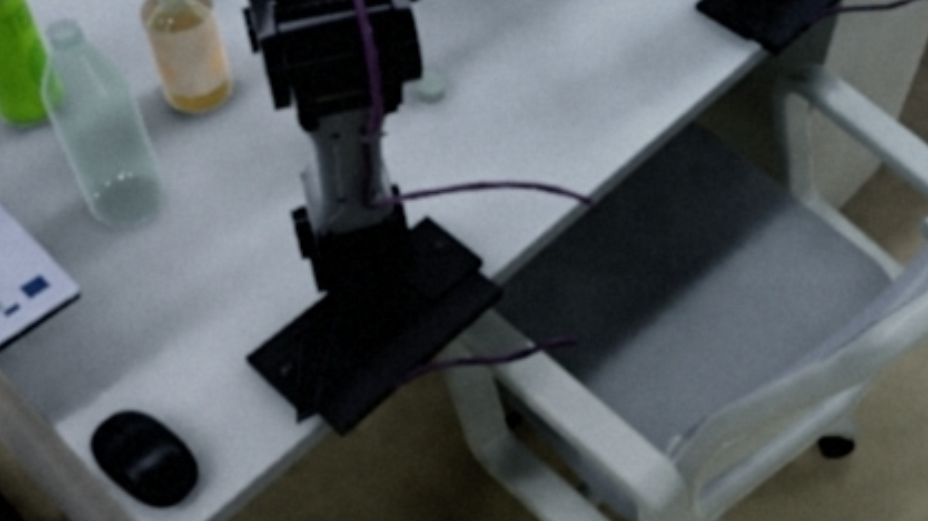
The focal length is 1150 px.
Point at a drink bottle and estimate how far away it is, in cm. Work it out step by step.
Position in the image: (168, 23)
Edges: (153, 55), (222, 38)
Span in the image = sqrt((222 - 153)^2 + (55 - 38)^2) = 71 px
True span: about 6.5 cm
Depth = focal length * true span / span in the image = 1150 * 6.5 / 71 = 105.3 cm
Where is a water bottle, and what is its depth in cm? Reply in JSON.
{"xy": [76, 103], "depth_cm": 93.9}
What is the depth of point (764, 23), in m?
1.277
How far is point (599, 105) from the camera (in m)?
1.196
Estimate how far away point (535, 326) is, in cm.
133.8
